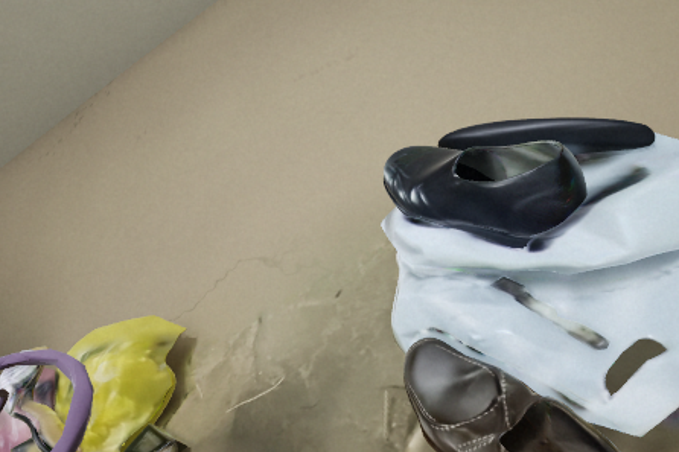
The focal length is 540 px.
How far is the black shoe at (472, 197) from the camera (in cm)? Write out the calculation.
Real size ≈ 21.1 cm
Endpoints: (393, 201), (587, 192)
Apparent size = sqrt((587 - 393)^2 + (201 - 192)^2) = 194 px
Depth = focal length * real size / apparent size = 540 * 21.1 / 194 = 58.7 cm
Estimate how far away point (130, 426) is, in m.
0.75
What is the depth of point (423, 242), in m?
0.60
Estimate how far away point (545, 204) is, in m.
0.50
